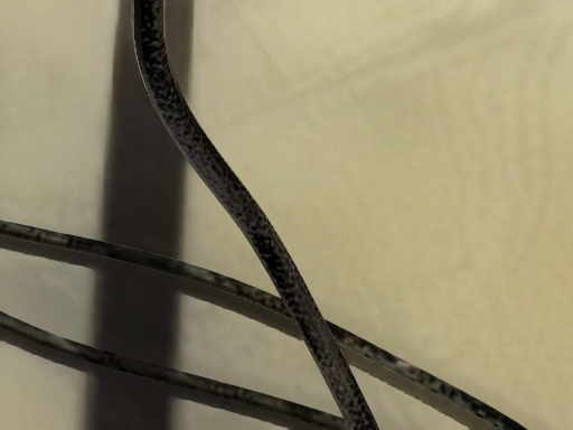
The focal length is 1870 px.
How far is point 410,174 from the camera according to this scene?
2.613ft

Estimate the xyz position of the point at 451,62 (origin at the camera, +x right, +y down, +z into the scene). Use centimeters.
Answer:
(7.3, -6.7, 82.3)

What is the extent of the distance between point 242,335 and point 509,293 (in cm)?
11.3

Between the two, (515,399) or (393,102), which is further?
(393,102)

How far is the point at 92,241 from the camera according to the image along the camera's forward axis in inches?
30.09

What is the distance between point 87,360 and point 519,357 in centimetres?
17.5

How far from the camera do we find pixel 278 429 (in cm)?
74.0

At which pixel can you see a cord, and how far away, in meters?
(302, 312), 0.485 meters

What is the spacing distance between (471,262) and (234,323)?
10.3cm

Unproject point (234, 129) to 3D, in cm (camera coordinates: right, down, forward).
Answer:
(-2.2, -3.7, 80.1)

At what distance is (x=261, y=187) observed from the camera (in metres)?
0.789

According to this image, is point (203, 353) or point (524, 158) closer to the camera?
point (203, 353)

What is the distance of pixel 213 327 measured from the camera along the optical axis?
0.758m

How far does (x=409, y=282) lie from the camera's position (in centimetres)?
77.3

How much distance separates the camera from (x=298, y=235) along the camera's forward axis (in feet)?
2.558

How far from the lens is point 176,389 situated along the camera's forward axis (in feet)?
2.445

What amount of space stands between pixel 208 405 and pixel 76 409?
0.052m
